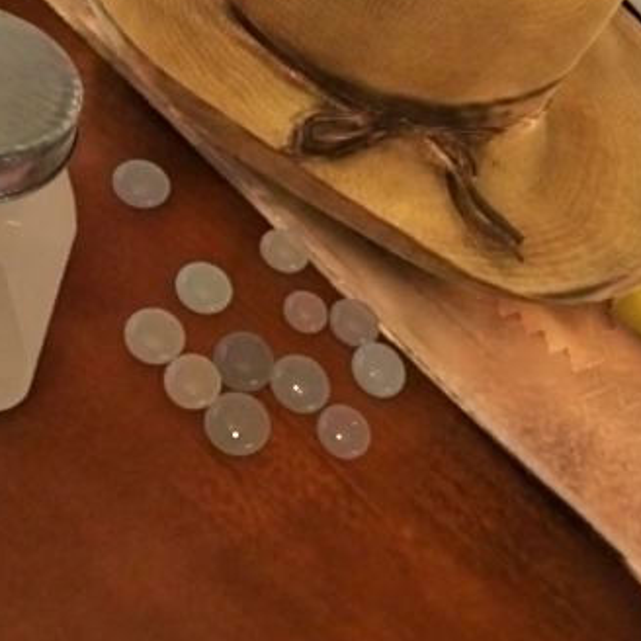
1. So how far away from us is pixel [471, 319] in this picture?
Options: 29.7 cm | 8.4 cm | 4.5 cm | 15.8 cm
29.7 cm
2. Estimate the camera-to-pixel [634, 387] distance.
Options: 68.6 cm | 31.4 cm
31.4 cm
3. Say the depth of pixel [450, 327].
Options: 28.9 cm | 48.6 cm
28.9 cm
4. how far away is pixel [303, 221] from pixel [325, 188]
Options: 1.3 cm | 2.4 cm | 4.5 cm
4.5 cm
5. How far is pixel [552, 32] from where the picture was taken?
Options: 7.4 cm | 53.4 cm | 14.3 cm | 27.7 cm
27.7 cm
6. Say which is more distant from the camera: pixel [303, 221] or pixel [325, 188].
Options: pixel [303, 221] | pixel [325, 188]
pixel [303, 221]
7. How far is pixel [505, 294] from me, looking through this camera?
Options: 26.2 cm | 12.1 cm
26.2 cm
